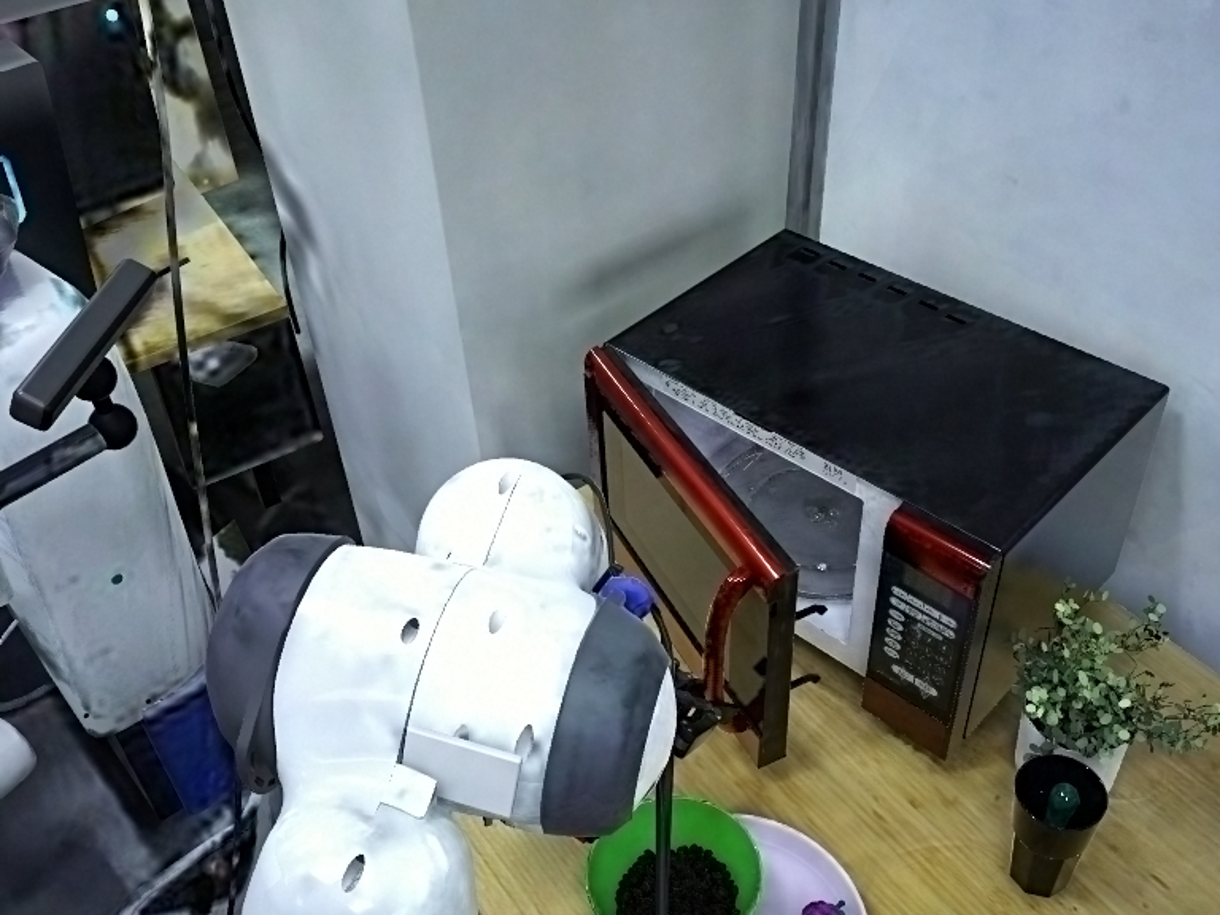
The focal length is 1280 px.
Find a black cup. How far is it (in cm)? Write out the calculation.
Position in the image: (1044, 871)
Edge pixels: (1012, 822), (1095, 830)
Span in pixels = √((1095 - 1012)² + (830 - 822)²) = 83 px
Actual span ≈ 7.1 cm
Distance from the camera = focal length · actual span / span in pixels = 1280 · 7.1 / 83 = 109.5 cm
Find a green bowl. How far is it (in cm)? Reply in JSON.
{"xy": [739, 853], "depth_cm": 117.4}
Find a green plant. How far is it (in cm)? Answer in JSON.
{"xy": [1090, 733], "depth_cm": 115.6}
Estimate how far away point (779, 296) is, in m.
1.42
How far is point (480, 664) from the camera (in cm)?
54.7
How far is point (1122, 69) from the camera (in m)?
1.20
